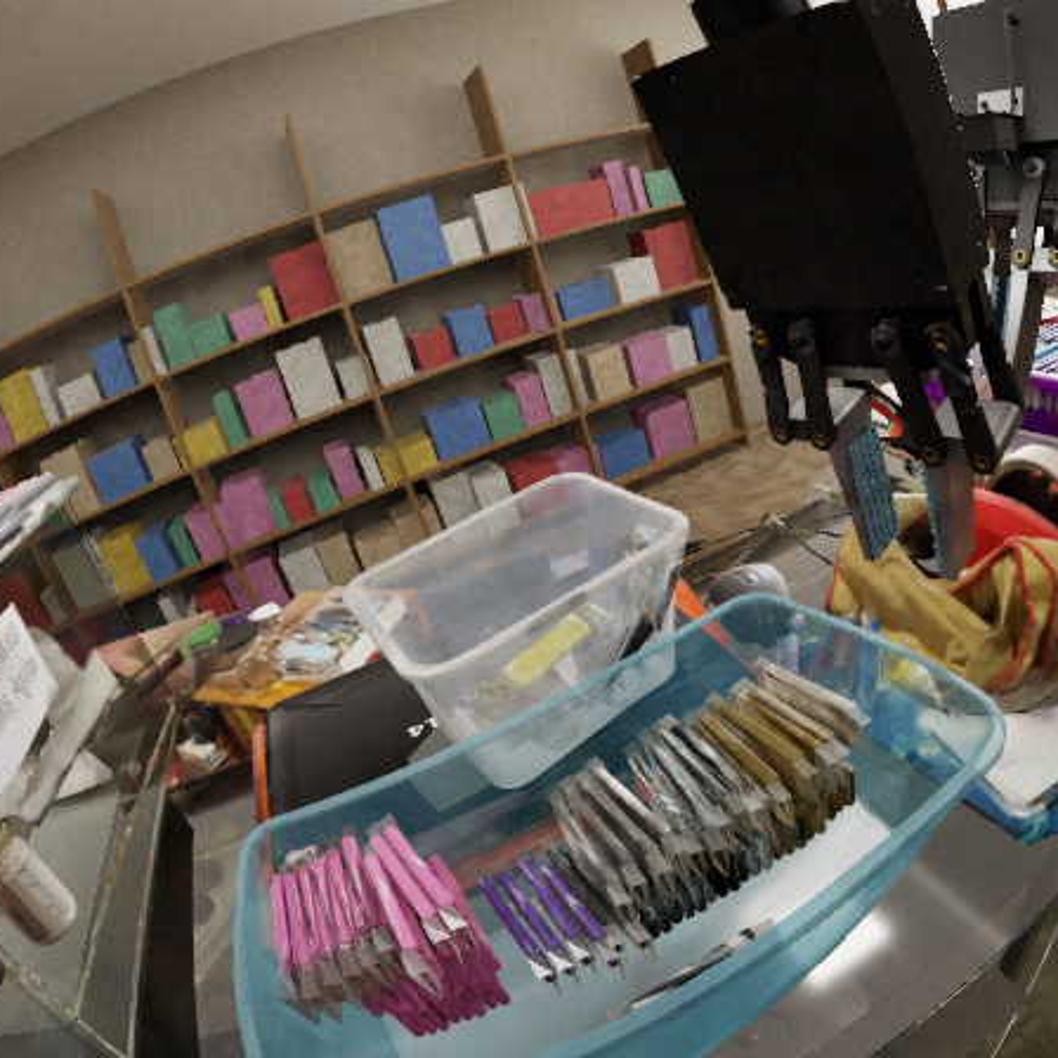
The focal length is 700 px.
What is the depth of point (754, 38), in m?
0.169
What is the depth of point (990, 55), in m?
0.268
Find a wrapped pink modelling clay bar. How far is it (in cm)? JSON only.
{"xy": [315, 910], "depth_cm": 27.8}
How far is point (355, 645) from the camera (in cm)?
151.2
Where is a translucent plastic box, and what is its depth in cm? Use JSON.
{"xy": [487, 596], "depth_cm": 50.4}
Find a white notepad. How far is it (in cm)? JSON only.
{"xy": [1033, 747], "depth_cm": 33.7}
